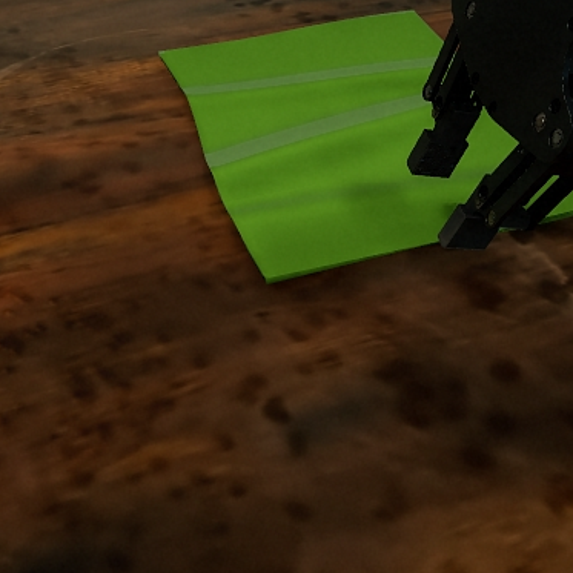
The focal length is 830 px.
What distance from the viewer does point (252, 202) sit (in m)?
0.38

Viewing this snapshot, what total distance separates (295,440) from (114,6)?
43.5cm

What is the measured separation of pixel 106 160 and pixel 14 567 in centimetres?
23.4

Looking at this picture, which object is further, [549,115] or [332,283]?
[332,283]

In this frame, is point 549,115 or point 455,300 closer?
point 549,115

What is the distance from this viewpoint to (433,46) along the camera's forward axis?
0.51 meters

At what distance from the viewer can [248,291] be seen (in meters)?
0.34

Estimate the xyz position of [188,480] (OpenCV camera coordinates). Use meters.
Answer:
(-0.031, 0.061, 0.265)

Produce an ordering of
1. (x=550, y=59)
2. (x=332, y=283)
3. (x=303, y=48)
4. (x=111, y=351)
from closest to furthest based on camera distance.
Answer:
(x=550, y=59), (x=111, y=351), (x=332, y=283), (x=303, y=48)

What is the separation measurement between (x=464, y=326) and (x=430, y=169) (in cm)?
6.7

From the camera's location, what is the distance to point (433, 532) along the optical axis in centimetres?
24.2

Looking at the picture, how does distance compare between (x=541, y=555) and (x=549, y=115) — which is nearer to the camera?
(x=541, y=555)

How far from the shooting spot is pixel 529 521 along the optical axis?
0.794 feet

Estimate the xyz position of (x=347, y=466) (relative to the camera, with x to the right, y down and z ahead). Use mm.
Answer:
(20, 57, 264)

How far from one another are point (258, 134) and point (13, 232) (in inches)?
5.16

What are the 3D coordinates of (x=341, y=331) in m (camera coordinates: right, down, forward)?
(0.021, 0.017, 0.314)

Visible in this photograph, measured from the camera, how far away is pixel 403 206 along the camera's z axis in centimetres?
37.0

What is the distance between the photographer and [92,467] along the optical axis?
0.27 meters

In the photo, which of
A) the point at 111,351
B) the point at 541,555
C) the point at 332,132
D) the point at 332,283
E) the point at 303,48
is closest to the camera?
the point at 541,555

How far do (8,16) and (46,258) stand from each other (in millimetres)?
313

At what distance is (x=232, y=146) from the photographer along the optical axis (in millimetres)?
424

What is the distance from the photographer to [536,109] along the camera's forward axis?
0.851 ft

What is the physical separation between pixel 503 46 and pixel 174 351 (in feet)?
0.52
